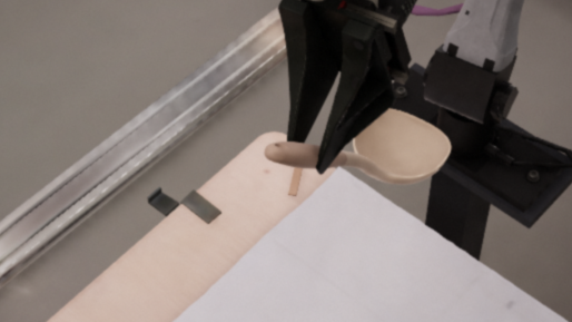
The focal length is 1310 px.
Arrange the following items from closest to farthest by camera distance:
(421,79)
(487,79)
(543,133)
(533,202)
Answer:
(487,79) → (533,202) → (421,79) → (543,133)

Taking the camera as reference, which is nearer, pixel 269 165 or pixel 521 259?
pixel 269 165

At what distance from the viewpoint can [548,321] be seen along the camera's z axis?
128.1cm

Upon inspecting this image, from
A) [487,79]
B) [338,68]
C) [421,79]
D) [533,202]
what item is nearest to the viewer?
[338,68]

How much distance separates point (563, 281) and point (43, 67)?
992 mm

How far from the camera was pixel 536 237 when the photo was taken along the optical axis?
2132mm

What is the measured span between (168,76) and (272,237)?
1.05m

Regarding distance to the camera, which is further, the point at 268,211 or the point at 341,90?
the point at 268,211

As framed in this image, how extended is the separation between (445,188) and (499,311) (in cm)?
21.4

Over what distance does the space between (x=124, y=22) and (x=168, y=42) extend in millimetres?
100

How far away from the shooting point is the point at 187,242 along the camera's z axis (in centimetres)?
136.5

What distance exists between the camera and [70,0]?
2468 mm

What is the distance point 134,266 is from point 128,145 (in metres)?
0.88

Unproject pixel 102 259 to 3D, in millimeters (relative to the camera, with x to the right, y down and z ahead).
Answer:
(-296, 158, 2106)

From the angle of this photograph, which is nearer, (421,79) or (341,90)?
(341,90)

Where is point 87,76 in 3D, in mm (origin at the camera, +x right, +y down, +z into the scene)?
(-358, -152, 2349)

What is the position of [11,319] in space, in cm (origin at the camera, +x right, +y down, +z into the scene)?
(-42.9, 24.7, 203.7)

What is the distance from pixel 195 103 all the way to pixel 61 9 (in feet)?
1.22

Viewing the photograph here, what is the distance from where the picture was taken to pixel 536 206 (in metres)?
1.36

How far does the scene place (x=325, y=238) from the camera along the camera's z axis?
4.411 feet

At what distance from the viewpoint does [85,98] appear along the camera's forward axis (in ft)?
7.60

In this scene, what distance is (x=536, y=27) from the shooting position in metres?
2.42

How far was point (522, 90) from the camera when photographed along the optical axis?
232.7 cm
